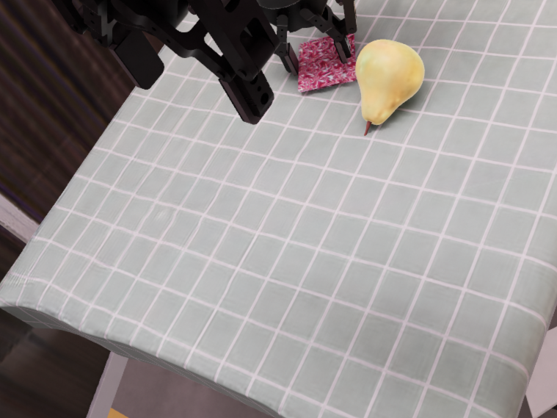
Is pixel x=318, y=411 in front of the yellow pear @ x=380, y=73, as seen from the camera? Yes
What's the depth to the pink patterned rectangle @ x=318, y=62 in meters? 0.827
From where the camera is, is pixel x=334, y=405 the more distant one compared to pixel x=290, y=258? No
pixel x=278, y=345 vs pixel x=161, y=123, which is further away pixel x=161, y=123
